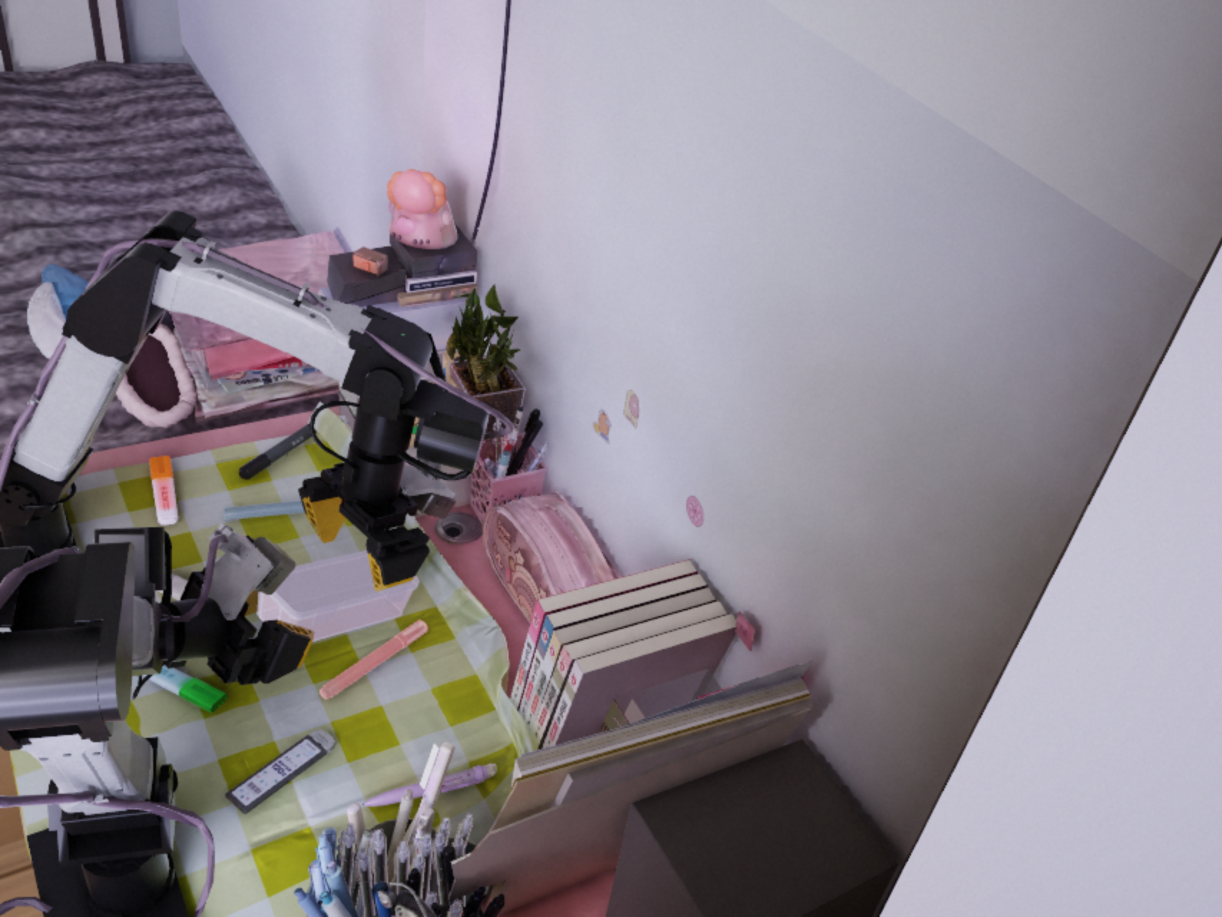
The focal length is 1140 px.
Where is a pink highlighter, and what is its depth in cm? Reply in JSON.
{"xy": [390, 649], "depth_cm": 124.4}
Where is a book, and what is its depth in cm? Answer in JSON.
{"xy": [609, 675], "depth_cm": 103.1}
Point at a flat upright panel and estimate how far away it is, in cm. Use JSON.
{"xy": [535, 844], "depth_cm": 91.6}
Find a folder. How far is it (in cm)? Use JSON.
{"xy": [629, 761], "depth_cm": 86.5}
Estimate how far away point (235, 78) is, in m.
2.284
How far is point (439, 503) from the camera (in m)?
1.227
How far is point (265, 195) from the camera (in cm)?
218.0
